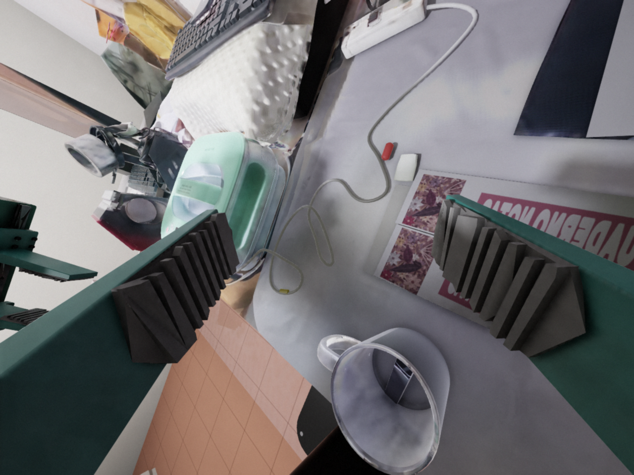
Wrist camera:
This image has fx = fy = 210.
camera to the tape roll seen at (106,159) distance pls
53.3 centimetres
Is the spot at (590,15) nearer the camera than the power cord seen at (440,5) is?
yep
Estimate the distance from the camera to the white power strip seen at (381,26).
34.4 centimetres
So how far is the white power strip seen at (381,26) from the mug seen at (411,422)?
54.2 centimetres
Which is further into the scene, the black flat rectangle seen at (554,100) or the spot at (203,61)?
the spot at (203,61)
